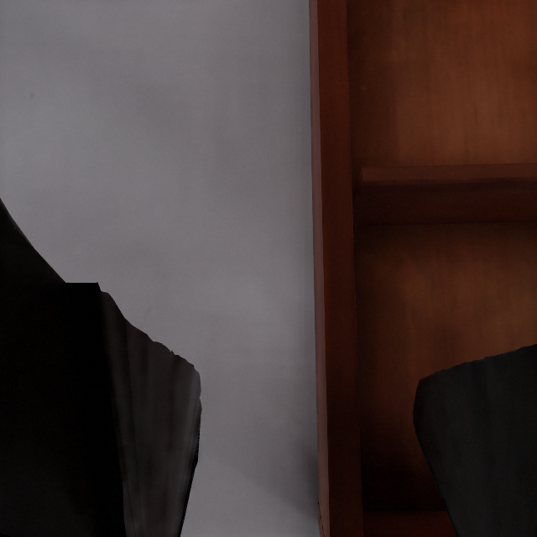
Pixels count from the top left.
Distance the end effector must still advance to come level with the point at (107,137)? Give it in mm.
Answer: 96
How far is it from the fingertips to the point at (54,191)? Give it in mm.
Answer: 116
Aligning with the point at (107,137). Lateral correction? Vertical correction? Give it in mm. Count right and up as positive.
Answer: -61, 21
